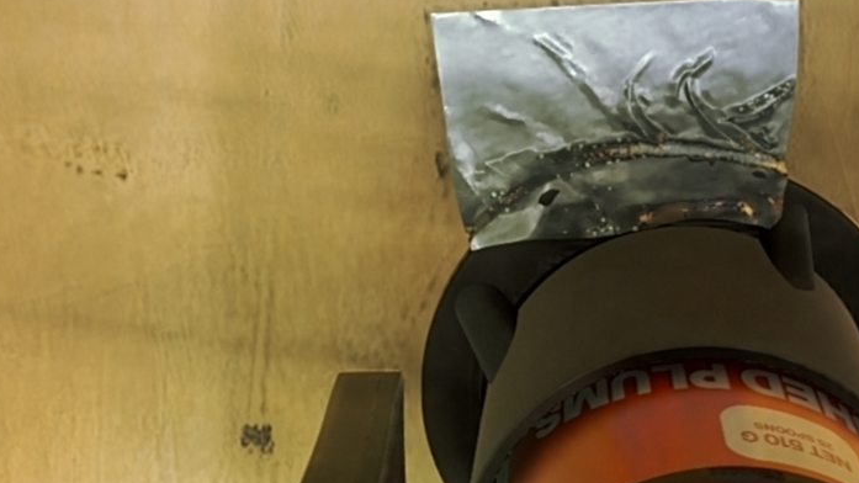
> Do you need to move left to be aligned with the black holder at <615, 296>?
Yep.
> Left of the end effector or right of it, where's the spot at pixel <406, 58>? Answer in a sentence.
In the photo, the spot at pixel <406, 58> is found to the left of the gripper.
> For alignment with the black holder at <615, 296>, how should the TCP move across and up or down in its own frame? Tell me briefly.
Shift 1.2cm to the left and 1.6cm down.
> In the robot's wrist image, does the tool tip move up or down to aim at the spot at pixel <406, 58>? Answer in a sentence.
To line up on the spot at pixel <406, 58>, the camera view shows the gripper should go up.
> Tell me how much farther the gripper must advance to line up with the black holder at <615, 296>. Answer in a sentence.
The approach depth from the fingertips to the black holder at <615, 296> is about 8.0cm.
